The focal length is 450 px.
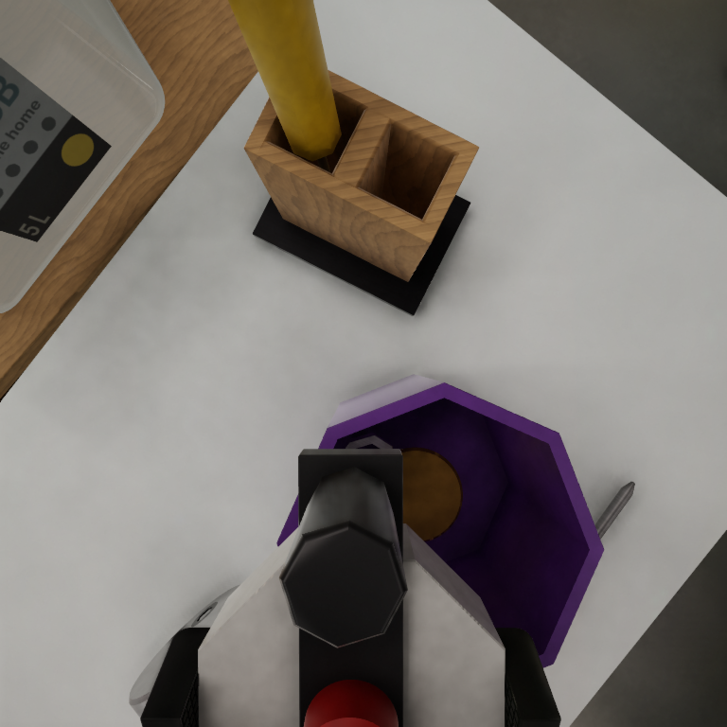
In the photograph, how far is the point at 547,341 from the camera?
202 millimetres

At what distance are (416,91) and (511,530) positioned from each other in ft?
0.635

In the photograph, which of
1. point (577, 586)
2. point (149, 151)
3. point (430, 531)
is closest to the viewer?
point (577, 586)

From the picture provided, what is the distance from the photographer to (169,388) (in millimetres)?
202

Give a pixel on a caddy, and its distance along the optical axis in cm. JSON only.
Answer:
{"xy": [377, 186], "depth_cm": 16.5}

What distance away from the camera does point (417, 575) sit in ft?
0.288

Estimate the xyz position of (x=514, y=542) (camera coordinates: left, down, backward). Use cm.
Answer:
(-5.7, 6.8, -16.9)

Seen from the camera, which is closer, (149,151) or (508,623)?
(508,623)

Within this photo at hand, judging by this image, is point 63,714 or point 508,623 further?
point 63,714

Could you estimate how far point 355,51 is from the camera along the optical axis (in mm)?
201

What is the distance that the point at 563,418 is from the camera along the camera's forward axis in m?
0.203

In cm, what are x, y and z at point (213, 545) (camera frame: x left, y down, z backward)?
(6.8, 8.3, -20.2)

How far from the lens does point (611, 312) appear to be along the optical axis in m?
0.202

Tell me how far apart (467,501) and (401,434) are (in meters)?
0.041

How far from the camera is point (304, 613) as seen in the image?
0.180 ft

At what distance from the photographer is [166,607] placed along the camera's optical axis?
20.2 cm

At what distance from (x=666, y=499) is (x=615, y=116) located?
17.5cm

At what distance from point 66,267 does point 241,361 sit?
10.7 centimetres

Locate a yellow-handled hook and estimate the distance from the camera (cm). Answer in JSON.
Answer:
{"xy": [294, 88], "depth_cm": 10.6}
